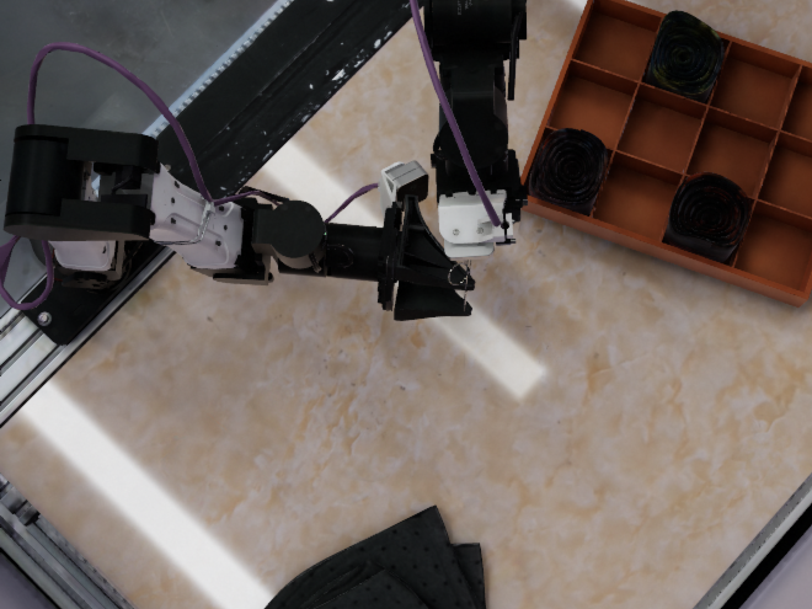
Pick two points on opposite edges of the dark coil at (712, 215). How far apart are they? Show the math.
True size ≈ 8.8 cm
Opposite edges: (671, 201), (746, 228)
Size in the image = sqrt((746 - 671)^2 + (228 - 201)^2) = 80 px
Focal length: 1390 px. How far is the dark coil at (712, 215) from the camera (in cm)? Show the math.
Distance = focal length * true size / size in the image = 1390 * 8.8 / 80 = 152.9 cm
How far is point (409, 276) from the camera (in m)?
1.375
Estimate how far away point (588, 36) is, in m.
1.648
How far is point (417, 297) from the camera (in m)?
1.427
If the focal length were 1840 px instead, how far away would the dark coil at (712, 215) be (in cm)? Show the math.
Distance = focal length * true size / size in the image = 1840 * 8.8 / 80 = 202.4 cm
